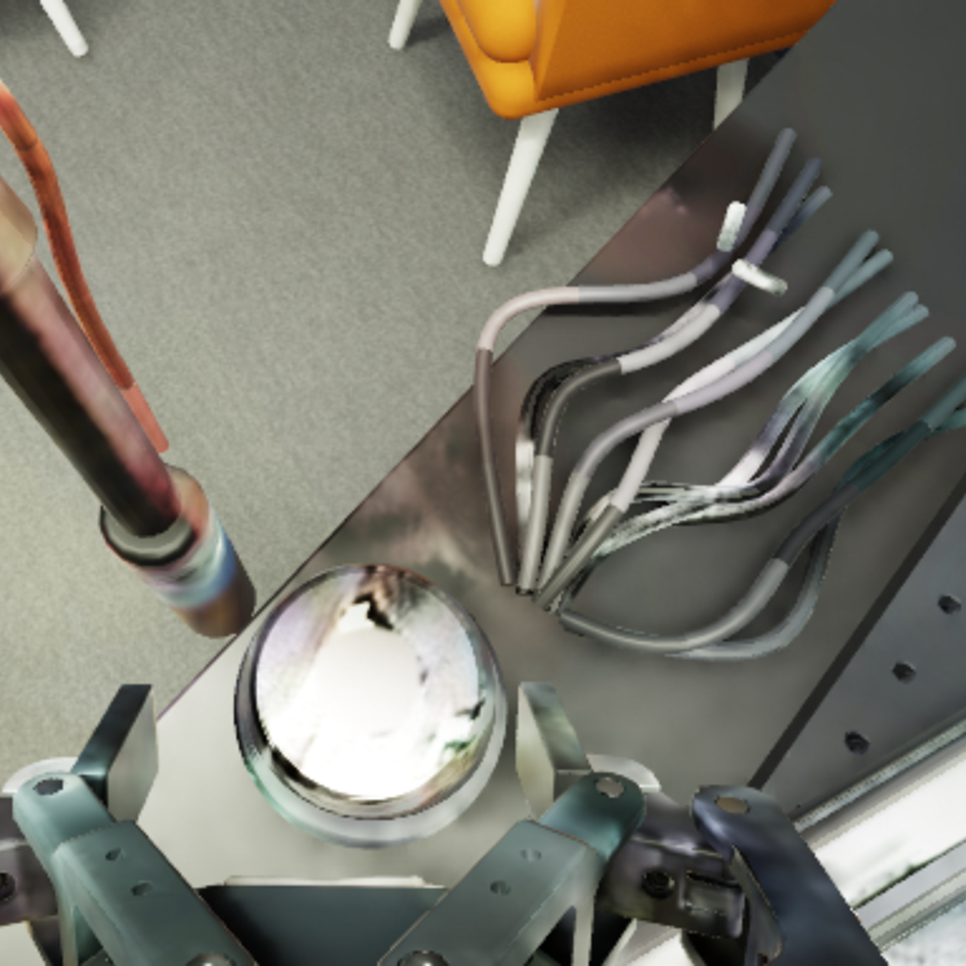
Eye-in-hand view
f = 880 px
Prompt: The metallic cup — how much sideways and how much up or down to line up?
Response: 1.4 centimetres to the right, 0.5 centimetres up

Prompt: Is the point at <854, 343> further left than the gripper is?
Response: no

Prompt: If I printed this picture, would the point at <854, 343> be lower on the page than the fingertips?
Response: no

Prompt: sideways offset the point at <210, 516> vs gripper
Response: 3.6 centimetres to the left

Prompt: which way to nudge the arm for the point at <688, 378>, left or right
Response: right

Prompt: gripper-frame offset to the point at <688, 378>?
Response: 11.5 centimetres to the right, 6.4 centimetres up, 10.5 centimetres forward

